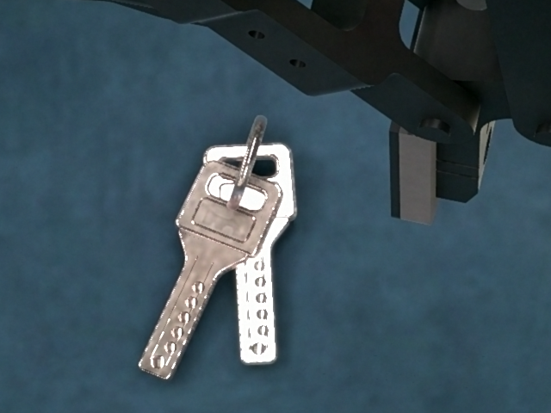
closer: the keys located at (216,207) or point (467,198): point (467,198)
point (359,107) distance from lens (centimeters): 61.3
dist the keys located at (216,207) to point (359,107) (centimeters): 3.6
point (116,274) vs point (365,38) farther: point (116,274)
